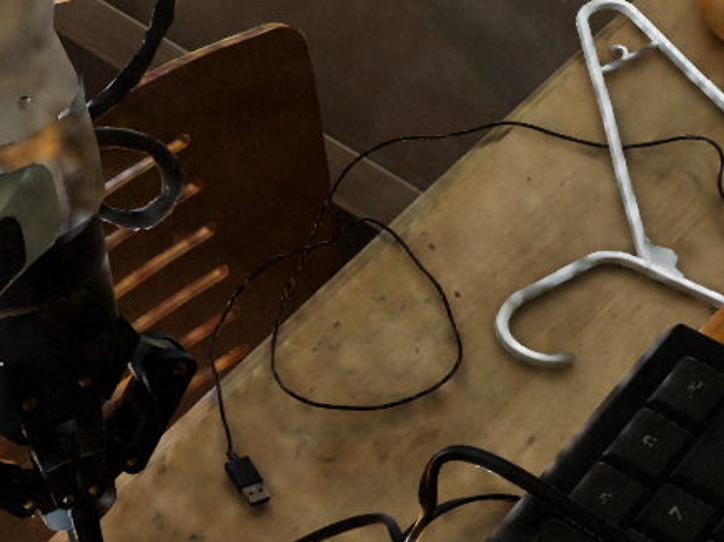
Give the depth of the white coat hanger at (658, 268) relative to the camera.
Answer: 46.2 inches
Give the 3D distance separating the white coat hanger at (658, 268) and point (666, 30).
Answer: 8.6 inches
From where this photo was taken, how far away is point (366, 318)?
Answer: 45.3 inches
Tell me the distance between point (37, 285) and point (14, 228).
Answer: 1.8 inches
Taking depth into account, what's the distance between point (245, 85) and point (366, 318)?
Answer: 7.5 inches
